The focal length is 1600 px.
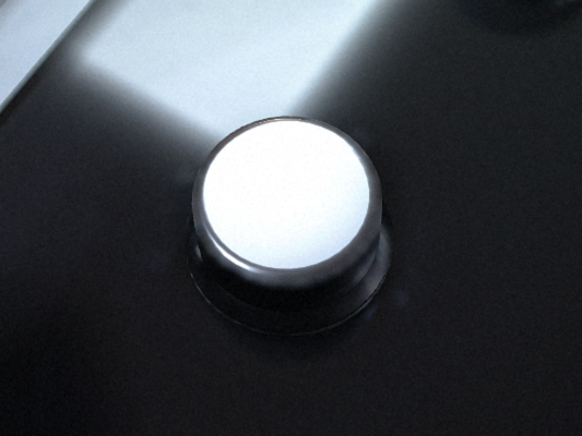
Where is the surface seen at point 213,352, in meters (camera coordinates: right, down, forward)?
(-0.017, 0.030, 0.353)

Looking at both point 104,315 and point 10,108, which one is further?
point 10,108

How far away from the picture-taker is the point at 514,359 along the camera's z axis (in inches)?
13.83

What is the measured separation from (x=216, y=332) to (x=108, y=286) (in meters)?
0.027

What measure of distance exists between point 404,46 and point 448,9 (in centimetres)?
1.5

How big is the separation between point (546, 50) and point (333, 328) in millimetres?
90

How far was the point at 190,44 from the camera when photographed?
391 mm

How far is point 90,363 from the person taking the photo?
353 millimetres

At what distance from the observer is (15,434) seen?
346mm

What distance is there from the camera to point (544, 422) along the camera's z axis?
1.130 feet

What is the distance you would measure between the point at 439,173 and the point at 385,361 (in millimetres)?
49

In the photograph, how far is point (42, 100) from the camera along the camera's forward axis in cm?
38.4

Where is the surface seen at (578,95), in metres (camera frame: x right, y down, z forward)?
(0.069, -0.029, 0.382)

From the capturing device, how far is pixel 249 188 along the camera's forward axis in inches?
13.62

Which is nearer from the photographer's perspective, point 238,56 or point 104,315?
point 104,315

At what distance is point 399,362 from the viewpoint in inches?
13.84

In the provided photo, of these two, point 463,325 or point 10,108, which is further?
point 10,108
